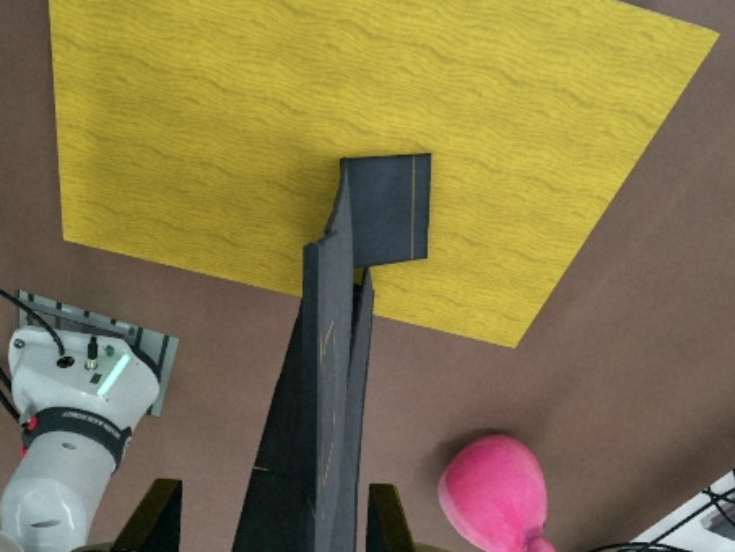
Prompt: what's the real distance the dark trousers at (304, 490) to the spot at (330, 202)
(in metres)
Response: 0.419 metres

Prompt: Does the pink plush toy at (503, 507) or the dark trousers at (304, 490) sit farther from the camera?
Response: the pink plush toy

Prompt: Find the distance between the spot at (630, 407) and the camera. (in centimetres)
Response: 85.0 centimetres

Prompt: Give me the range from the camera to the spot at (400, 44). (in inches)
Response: 17.8 inches

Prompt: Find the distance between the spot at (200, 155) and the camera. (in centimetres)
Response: 50.9 centimetres

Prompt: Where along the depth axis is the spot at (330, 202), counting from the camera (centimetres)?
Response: 53.9 centimetres

